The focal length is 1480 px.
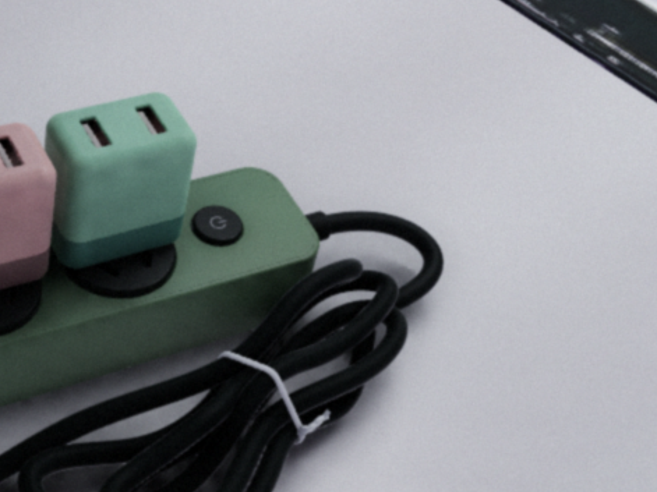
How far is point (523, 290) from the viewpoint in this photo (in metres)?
0.534

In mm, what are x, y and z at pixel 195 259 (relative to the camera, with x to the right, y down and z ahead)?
(-42, 4, 472)

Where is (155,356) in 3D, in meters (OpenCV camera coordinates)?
(-0.056, 0.035, 0.477)

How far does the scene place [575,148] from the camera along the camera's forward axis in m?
0.594

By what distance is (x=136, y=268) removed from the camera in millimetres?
461

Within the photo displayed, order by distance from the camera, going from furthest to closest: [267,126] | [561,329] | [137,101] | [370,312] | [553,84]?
[553,84] → [267,126] → [561,329] → [370,312] → [137,101]

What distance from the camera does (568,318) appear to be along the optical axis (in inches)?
20.81

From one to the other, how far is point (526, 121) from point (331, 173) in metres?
0.094

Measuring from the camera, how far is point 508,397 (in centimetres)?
49.8

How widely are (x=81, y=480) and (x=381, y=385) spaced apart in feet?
0.347

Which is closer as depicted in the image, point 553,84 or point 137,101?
point 137,101

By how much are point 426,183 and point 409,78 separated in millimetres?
61

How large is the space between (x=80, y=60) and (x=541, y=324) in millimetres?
204

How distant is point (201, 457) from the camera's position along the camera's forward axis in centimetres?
43.7

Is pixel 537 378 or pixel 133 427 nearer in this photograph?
pixel 133 427

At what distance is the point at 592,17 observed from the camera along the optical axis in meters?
0.657

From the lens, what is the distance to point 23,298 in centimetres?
44.4
